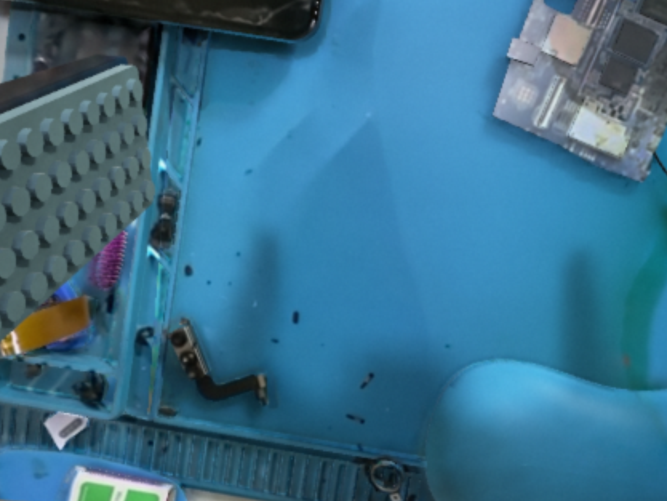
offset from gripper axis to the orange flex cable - left by 0.140 m / down by 0.105 m
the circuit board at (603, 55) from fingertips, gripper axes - right by 0.056 m / down by 0.012 m / forward by 0.134 m
